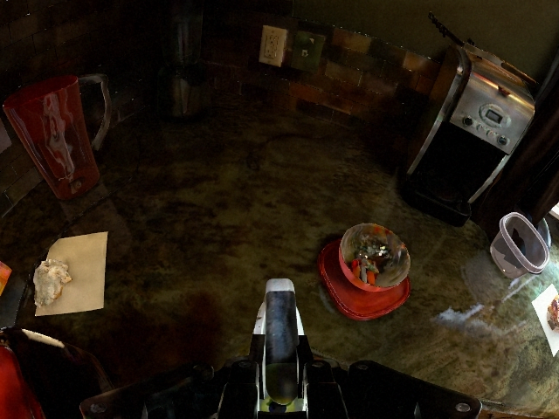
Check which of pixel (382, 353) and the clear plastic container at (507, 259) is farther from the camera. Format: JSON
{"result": "clear plastic container at (507, 259)"}
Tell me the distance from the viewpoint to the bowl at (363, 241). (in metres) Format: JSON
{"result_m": 0.464}
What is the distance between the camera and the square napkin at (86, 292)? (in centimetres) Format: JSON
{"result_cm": 35.3}
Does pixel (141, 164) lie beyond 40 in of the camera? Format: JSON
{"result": false}
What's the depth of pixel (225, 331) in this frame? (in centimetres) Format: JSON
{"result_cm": 36.2}
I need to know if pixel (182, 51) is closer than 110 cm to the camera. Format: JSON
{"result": true}
